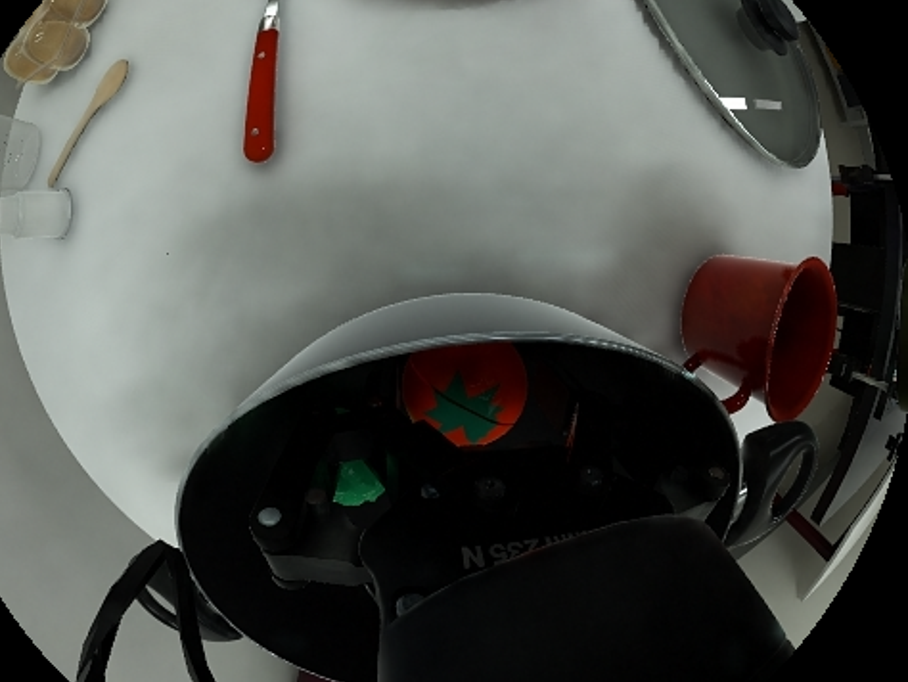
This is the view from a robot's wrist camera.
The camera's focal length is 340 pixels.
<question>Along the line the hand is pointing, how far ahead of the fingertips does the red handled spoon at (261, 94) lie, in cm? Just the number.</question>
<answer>2.3</answer>
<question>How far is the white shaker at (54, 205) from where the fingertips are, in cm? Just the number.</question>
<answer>32.7</answer>
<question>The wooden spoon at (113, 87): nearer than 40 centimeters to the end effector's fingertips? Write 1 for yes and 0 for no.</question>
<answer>1</answer>
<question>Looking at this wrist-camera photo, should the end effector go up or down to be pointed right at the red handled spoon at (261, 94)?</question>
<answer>up</answer>
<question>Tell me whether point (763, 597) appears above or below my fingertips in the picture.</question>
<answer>below</answer>
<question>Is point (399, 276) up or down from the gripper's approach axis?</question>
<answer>up</answer>
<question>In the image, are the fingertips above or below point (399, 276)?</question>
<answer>below</answer>
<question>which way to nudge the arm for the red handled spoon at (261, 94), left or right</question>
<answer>left</answer>
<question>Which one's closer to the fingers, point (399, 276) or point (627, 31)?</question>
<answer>point (399, 276)</answer>
